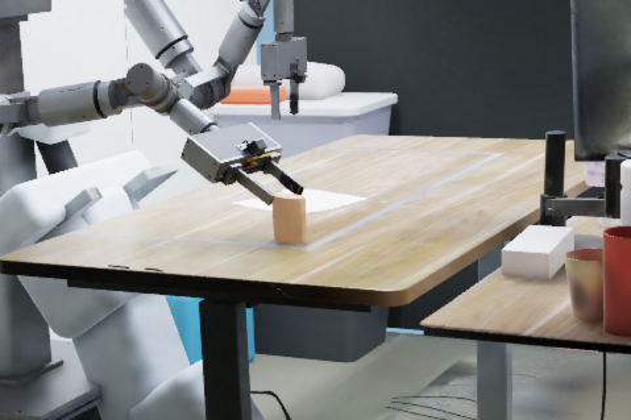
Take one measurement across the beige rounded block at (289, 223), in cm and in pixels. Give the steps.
Physical span ≈ 8.4 cm
Edges: (289, 193), (289, 243)
Span in pixels = 243 - 193 = 50 px
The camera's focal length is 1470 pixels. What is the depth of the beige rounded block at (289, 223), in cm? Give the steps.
Distance = focal length × physical span / span in pixels = 1470 × 8.4 / 50 = 247.0 cm
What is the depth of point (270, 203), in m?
2.466
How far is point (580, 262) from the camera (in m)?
2.062
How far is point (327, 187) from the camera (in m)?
3.001
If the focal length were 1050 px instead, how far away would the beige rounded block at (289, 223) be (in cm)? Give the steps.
Distance = focal length × physical span / span in pixels = 1050 × 8.4 / 50 = 176.4 cm
